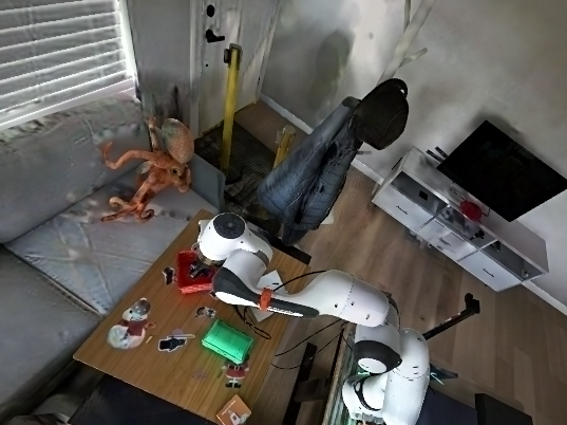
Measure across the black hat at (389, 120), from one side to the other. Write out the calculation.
Real span ≈ 19.0 cm
Edge pixels: (365, 96), (402, 133)
Span in the image = √((402 − 365)² + (133 − 96)²) = 52 px
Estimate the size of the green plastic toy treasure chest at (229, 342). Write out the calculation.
Real span ≈ 13.5 cm
Edge pixels: (208, 330), (247, 352)
Span in the image = √((247 − 208)² + (352 − 330)²) = 45 px
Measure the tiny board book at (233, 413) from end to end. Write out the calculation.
Real span ≈ 7.2 cm
Edge pixels: (224, 404), (242, 422)
Span in the image = √((242 − 224)² + (422 − 404)²) = 25 px
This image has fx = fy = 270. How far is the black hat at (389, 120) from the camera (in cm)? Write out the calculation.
Depth = focal length × real span ÷ span in the image = 270 × 19.0 ÷ 52 = 98.7 cm
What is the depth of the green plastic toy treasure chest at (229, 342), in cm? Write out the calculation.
Depth = focal length × real span ÷ span in the image = 270 × 13.5 ÷ 45 = 81.0 cm
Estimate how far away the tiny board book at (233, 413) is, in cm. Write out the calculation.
Depth = focal length × real span ÷ span in the image = 270 × 7.2 ÷ 25 = 77.8 cm
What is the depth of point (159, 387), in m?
0.75
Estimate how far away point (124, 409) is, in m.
1.10
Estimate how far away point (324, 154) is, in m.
1.15
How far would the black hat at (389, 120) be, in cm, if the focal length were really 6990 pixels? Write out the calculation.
Depth = focal length × real span ÷ span in the image = 6990 × 19.0 ÷ 52 = 2554.0 cm
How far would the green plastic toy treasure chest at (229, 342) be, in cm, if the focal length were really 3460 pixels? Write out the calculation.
Depth = focal length × real span ÷ span in the image = 3460 × 13.5 ÷ 45 = 1038.0 cm
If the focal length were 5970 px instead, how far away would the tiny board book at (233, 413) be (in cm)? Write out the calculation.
Depth = focal length × real span ÷ span in the image = 5970 × 7.2 ÷ 25 = 1719.4 cm
